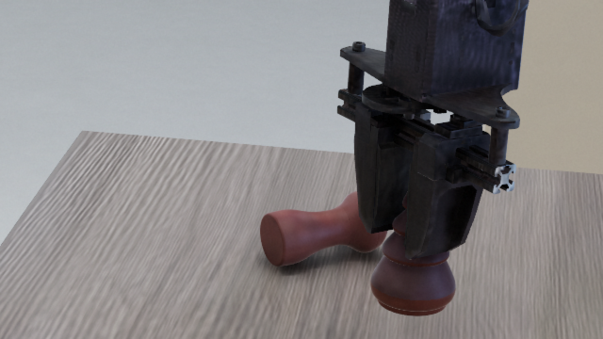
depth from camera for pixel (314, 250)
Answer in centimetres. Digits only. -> 79.0
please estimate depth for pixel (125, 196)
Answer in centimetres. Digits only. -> 86.5
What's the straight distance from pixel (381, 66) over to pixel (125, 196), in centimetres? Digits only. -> 21.7
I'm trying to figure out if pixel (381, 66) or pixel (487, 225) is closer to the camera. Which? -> pixel (381, 66)
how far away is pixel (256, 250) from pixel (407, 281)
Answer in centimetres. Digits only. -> 13.4
